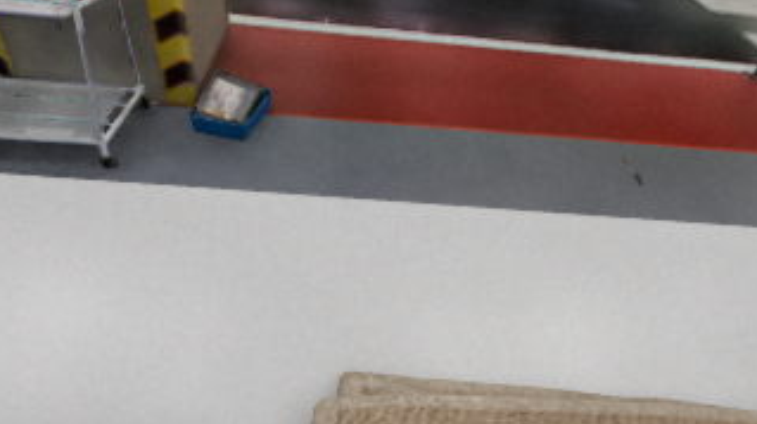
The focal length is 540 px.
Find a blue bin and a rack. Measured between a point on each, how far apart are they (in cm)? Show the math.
Blue bin: pixel (214, 110), depth ≈ 192.2 cm
Rack: pixel (58, 124), depth ≈ 176.0 cm
Gap across the image ≈ 46.7 cm
Depth gap = 192.2 - 176.0 = 16.2 cm
Distance = √(gap across the image² + depth gap²) = √(46.7² + 16.2²) = 49.4 cm
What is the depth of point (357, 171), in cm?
187.4
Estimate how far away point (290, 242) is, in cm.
44.5
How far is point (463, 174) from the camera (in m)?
1.929
